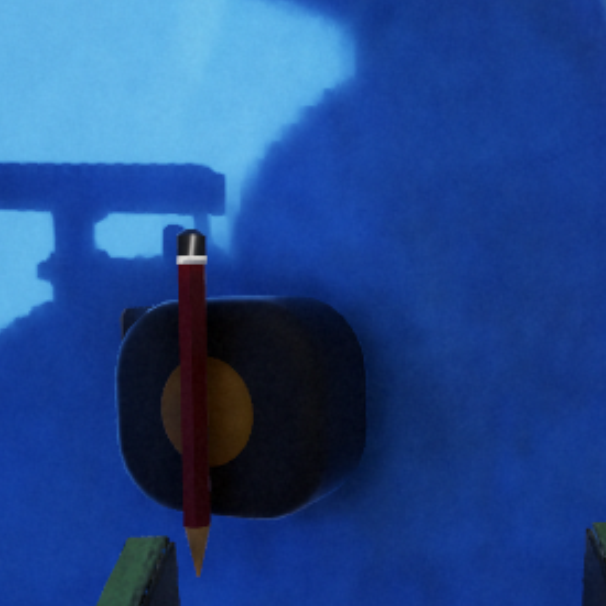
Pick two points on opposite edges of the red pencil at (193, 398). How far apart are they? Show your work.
True size ≈ 9.2 cm
Endpoints: (191, 229), (197, 577)
Size in pixels = √((197 − 191)² + (577 − 229)²) = 348 px
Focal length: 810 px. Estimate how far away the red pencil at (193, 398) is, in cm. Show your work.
Distance from the camera = focal length × true size / size in pixels = 810 × 9.2 / 348 = 21.4 cm
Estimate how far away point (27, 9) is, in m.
0.263
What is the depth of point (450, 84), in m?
0.224
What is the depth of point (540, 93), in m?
0.215
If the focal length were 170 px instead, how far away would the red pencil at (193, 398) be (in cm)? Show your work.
Distance from the camera = focal length × true size / size in pixels = 170 × 9.2 / 348 = 4.5 cm
